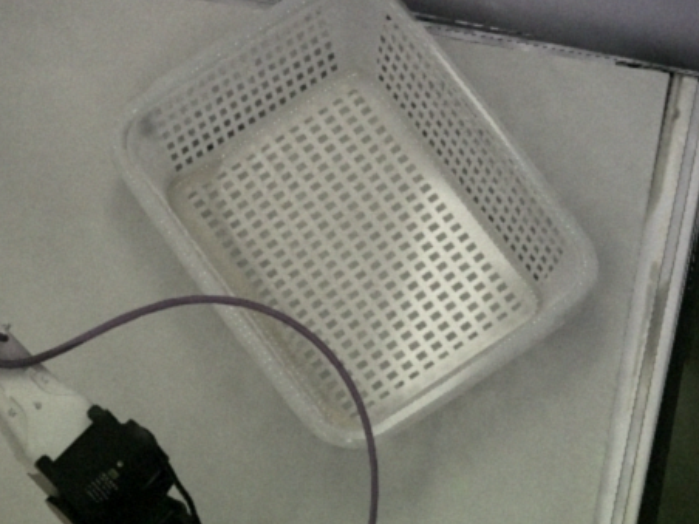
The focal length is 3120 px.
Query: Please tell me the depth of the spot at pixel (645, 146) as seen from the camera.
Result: 2.59 meters from the camera.
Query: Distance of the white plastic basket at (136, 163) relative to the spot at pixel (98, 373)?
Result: I'd say 0.17 meters.
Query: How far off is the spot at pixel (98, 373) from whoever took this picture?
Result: The depth is 2.52 meters.
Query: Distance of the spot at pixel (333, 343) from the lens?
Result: Roughly 2.53 meters.
